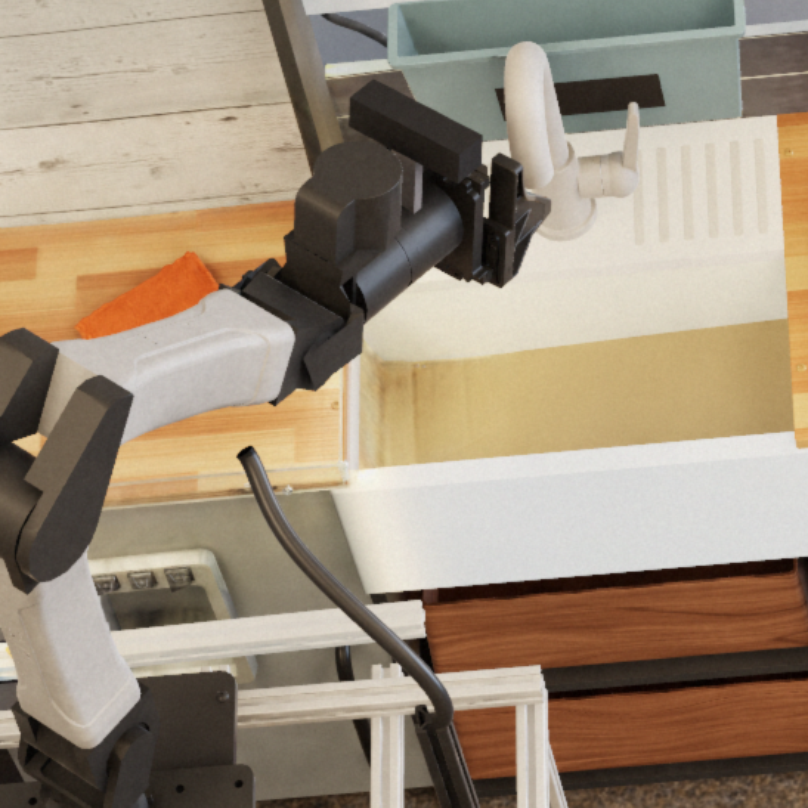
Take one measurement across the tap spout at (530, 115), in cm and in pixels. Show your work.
Physical span ≈ 9.9 cm
Endpoints: (515, 45), (546, 184)
Span in pixels = √((546 − 515)² + (184 − 45)²) = 142 px
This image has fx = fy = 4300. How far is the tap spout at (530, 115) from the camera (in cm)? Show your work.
Distance from the camera = focal length × physical span ÷ span in pixels = 4300 × 9.9 ÷ 142 = 299.8 cm
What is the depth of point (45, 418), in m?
2.609
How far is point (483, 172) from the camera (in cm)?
297.7
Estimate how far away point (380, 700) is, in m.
2.942
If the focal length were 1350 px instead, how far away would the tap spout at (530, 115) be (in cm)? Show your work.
Distance from the camera = focal length × physical span ÷ span in pixels = 1350 × 9.9 ÷ 142 = 94.1 cm
